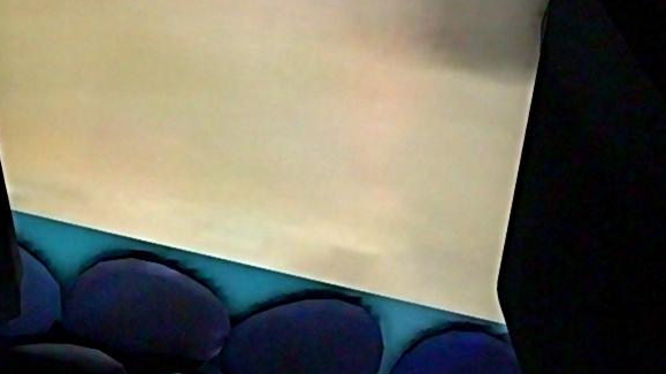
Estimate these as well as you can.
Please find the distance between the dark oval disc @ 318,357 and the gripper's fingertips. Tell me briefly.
7.2cm.
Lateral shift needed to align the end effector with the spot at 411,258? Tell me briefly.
Just about 1.9cm to the right.
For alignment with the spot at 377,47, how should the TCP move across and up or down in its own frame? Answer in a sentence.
Shift 1.3cm to the right and 1.7cm down.
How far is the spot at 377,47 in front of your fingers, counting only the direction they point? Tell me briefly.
Estimated 3.9cm.
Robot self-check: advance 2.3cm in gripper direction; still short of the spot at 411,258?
yes
